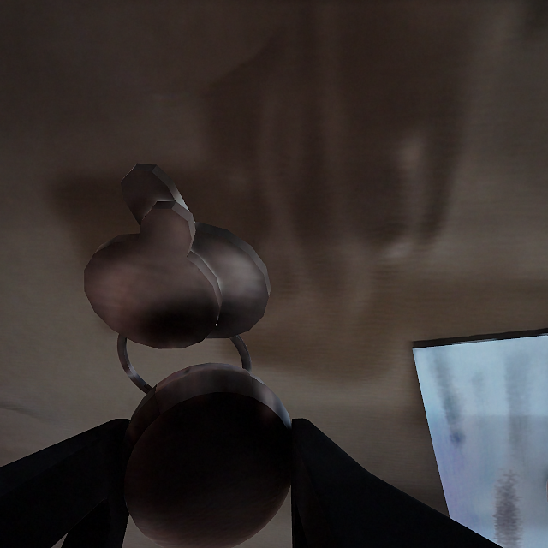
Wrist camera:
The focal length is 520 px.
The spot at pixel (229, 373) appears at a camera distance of 3.1 in.
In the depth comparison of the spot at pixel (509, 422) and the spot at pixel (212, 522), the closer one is the spot at pixel (212, 522).
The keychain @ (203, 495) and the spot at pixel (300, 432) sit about 0.9 in from each other.
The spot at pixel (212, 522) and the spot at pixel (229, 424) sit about 1.1 in from each other.
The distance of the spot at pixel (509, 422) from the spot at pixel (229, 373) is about 5.4 in.
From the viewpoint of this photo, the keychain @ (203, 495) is 3.5 in away.
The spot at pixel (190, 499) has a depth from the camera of 3.5 in.
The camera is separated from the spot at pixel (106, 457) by 3.2 in.
